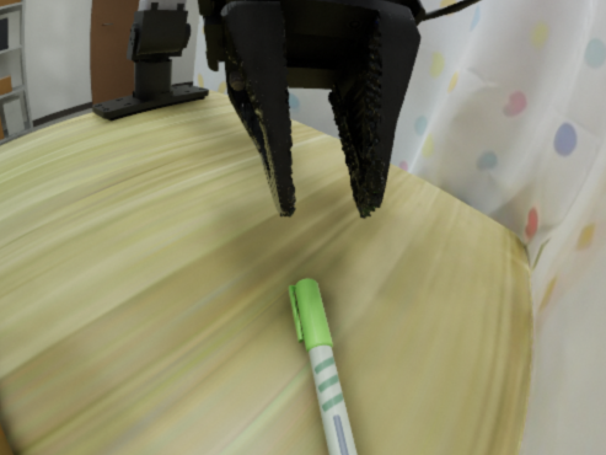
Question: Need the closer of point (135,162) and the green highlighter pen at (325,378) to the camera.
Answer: The green highlighter pen at (325,378).

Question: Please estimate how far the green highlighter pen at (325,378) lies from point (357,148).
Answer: 9.9 centimetres.

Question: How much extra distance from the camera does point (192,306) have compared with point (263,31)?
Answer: 5.3 centimetres.

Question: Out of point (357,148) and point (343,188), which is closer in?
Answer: Point (357,148).

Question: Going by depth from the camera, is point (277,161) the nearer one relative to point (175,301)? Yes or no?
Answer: Yes.

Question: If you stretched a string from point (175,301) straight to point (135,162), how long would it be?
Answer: 16.6 centimetres.

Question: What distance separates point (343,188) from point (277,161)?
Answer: 17.0 centimetres.

